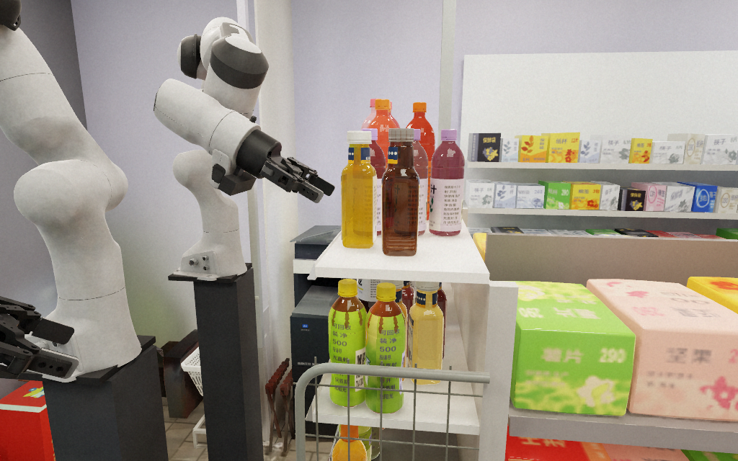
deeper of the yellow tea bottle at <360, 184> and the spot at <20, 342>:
yellow tea bottle at <360, 184>
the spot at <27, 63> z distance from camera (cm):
72
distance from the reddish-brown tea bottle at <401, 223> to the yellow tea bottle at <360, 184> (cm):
10
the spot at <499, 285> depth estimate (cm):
63
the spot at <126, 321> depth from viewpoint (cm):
86
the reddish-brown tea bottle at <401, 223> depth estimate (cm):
69
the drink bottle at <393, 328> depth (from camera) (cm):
67
